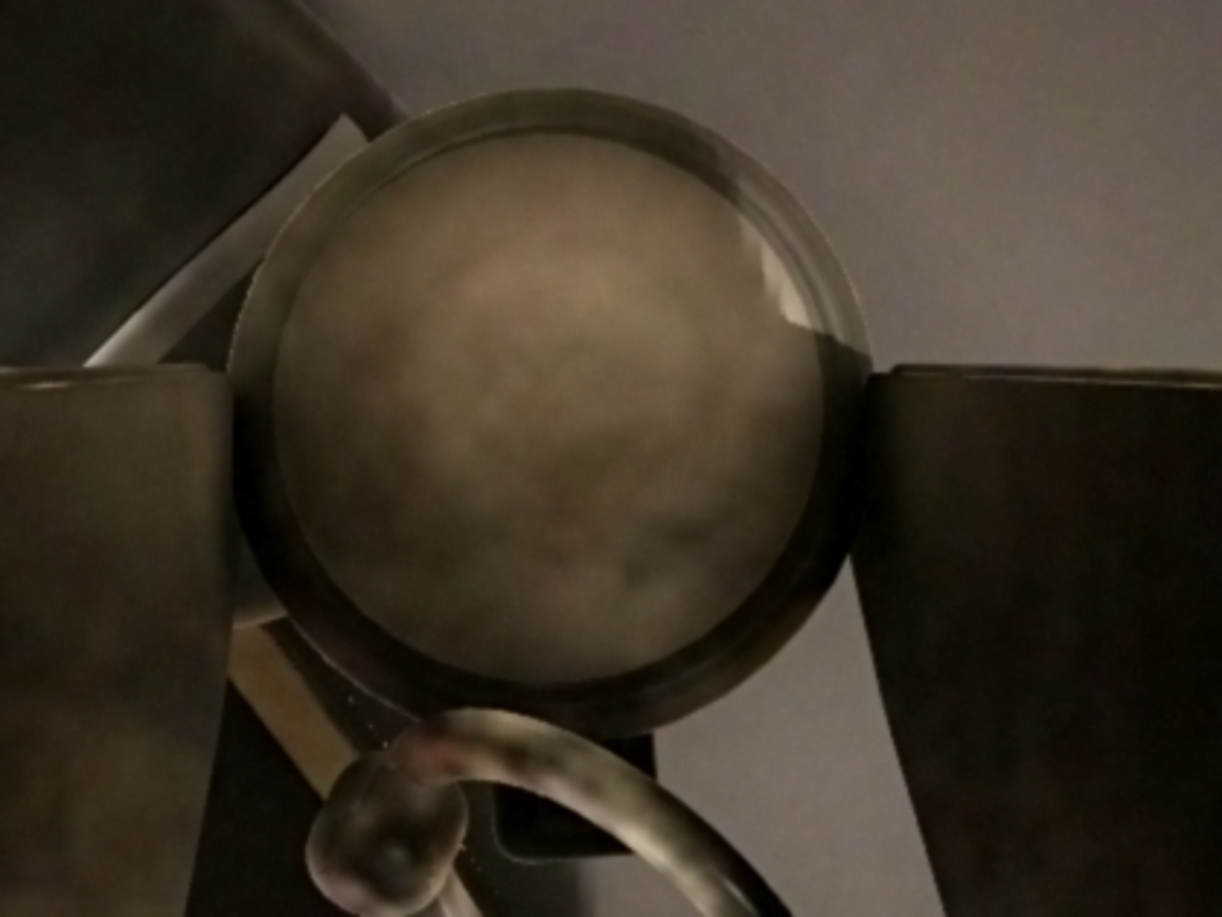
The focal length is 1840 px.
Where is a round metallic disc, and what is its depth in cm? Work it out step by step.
Pixel: (528, 344)
Edge pixels: (551, 88), (551, 861)
Size in the image = 861 - 88 = 773 px
Actual size ≈ 4.1 cm
Distance from the camera = focal length * actual size / size in the image = 1840 * 4.1 / 773 = 9.8 cm
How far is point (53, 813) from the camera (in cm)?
6.1
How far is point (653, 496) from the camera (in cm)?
9.6
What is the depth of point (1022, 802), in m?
0.075
